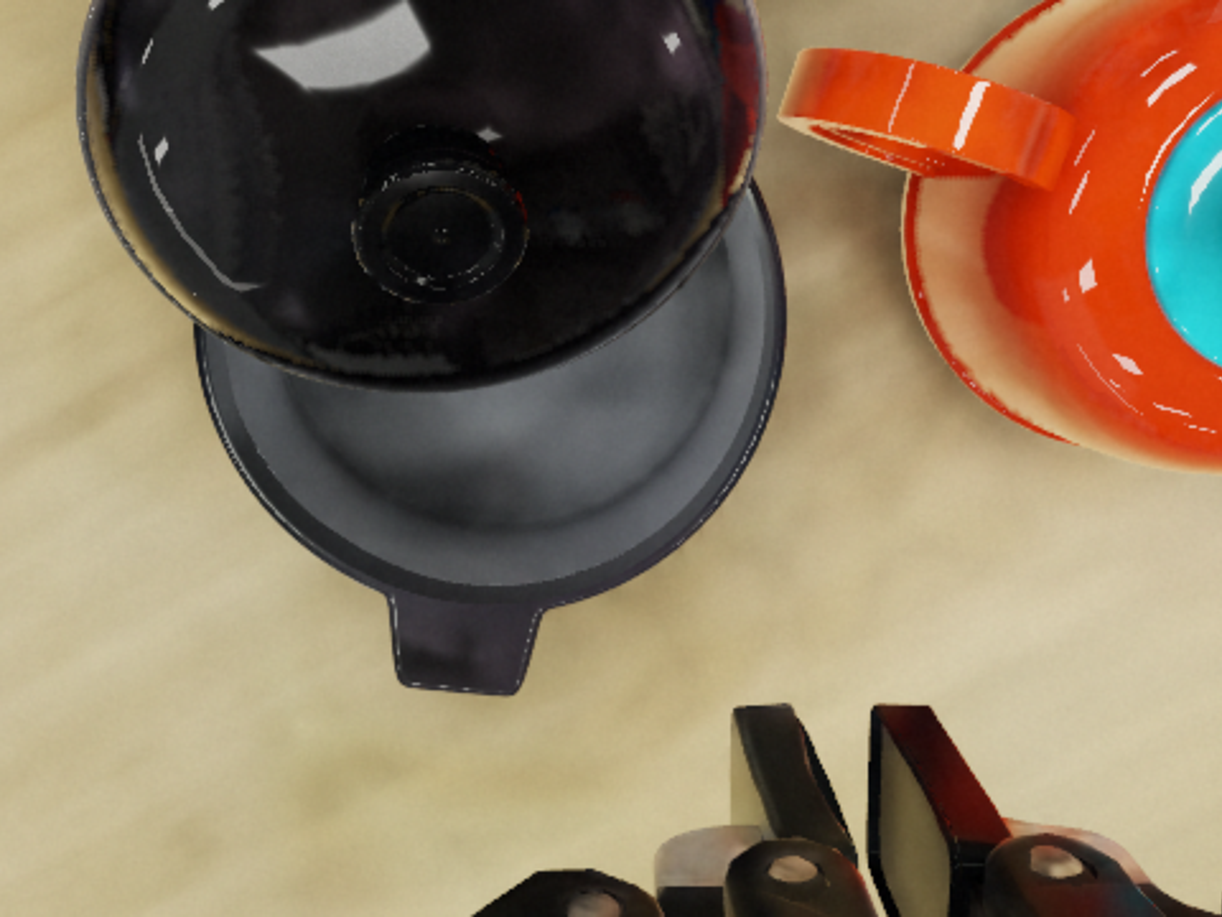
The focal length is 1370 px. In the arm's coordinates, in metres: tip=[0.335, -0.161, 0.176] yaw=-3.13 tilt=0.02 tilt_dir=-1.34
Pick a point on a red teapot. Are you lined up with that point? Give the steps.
Red teapot: at (1019, 329)
Spot straight below the gripper: (694, 464)
Error right in the image ~ 0.057 m
Error up in the image ~ 0.040 m
Image right, in the arm's axes = (cos(yaw), sin(yaw)) = (cos(-3.13), sin(-3.13)) = (-1.000, -0.012)
Image up, in the arm's axes = (-sin(yaw), cos(yaw)) = (0.012, -1.000)
Move = error right * image right + error up * image up = 0.057 * (-1.000, -0.012) + 0.040 * (0.012, -1.000) = (-0.057, -0.041) m
New position = tip + move = (0.335, -0.161) + (-0.057, -0.041) = (0.278, -0.202) m
Length of the move = sqrt((-0.057)**2 + (-0.041)**2) = 0.070 m
Lined up (within 0.02 m)? 0.070 >= 0.02, so no
